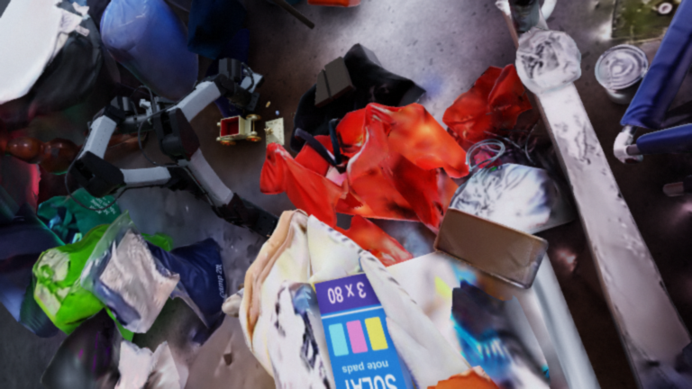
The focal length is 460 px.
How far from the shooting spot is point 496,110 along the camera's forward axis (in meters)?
1.147

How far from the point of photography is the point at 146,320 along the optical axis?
1403mm

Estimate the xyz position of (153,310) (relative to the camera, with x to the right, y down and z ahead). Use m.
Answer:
(-0.583, 0.351, 1.388)

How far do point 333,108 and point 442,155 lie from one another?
348 millimetres

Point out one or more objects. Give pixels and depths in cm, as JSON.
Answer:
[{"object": "cream carriage jewellery box", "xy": [231, 130], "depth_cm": 165.7}, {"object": "brown rectangular block", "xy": [468, 245], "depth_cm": 74.5}, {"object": "round container", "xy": [631, 67], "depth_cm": 97.5}]

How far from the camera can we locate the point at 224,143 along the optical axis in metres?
1.692

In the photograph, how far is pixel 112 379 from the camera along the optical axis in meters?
1.523

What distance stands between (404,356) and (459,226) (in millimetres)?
225

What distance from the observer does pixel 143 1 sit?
4.841ft

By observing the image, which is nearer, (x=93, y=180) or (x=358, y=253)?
(x=358, y=253)

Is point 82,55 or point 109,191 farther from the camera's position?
point 82,55

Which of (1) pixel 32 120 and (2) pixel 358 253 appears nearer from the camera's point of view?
(2) pixel 358 253

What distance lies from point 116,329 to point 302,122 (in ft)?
3.058

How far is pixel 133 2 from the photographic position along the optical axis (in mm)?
1491

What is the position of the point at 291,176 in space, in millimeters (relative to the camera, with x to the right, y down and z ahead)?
(-132, -43, 1109)

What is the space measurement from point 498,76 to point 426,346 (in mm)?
779

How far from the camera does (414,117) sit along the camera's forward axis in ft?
3.424

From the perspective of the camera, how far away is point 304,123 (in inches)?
51.84
